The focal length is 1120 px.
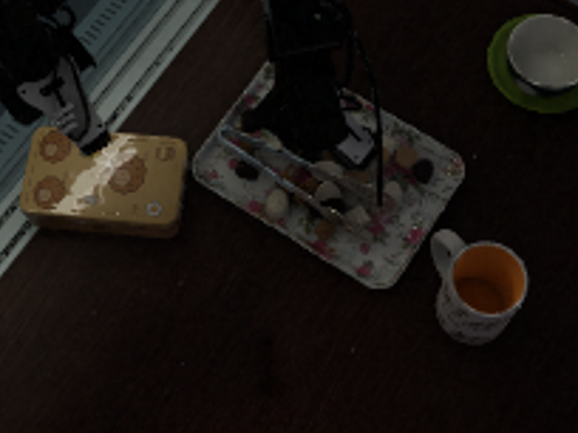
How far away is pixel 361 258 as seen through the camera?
1.400 metres

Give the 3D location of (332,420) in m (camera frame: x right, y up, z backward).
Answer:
(0.052, -0.240, -1.330)

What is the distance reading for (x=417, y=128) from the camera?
1473 mm

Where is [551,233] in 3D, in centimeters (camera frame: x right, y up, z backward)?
(33.4, -2.2, -142.1)

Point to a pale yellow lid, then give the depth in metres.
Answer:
(66, 176), 1.380 metres

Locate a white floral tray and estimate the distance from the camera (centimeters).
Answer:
(213,159), 144.7 centimeters

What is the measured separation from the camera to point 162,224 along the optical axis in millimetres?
1359

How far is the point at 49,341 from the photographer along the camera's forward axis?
4.464ft

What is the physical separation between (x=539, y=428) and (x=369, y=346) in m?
0.222

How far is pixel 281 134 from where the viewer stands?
123.1 centimetres

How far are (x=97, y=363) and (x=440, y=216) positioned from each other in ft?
1.519

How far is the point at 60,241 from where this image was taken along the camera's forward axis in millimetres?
1407

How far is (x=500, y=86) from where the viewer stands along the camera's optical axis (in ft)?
4.838

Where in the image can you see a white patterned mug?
(483,275)

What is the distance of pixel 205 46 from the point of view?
4.966ft
